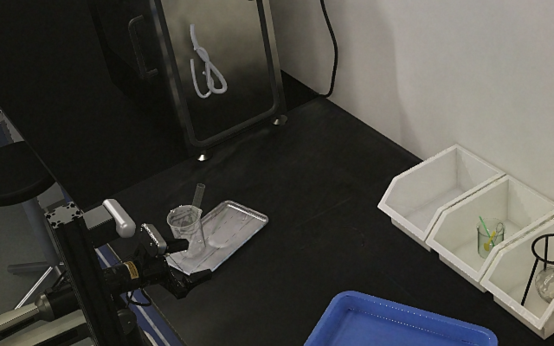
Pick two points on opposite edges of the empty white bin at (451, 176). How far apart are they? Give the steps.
Real span ≈ 24.0 cm
Edge pixels: (399, 229), (472, 153)
Span in the image = √((472 − 399)² + (229 − 153)²) = 105 px
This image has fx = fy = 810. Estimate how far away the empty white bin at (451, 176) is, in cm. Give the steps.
Distance from the camera = focal length × real span / span in the image = 810 × 24.0 / 105 = 185.1 cm
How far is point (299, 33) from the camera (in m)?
2.32
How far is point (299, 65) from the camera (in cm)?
239.9
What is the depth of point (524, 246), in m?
1.61
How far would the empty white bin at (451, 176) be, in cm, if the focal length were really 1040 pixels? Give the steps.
Distance from the camera = focal length × real span / span in the image = 1040 × 24.0 / 105 = 237.7 cm
